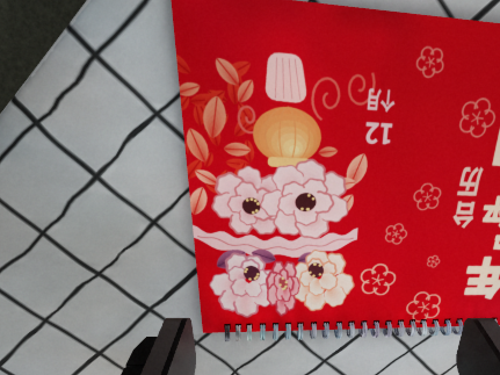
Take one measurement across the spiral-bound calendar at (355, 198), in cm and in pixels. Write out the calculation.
Physical span ≈ 18.9 cm
Edges: (340, 338), (377, 9)
Apparent span = √((377 − 340)² + (338 − 9)²) = 331 px
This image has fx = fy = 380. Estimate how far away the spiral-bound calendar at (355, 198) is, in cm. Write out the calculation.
Distance = focal length × physical span / apparent span = 380 × 18.9 / 331 = 21.7 cm
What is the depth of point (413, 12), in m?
0.186
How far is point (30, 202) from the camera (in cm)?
20.3
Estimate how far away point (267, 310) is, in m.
0.235
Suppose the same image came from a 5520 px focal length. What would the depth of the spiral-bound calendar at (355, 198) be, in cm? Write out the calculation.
Distance = focal length × physical span / apparent span = 5520 × 18.9 / 331 = 315.2 cm
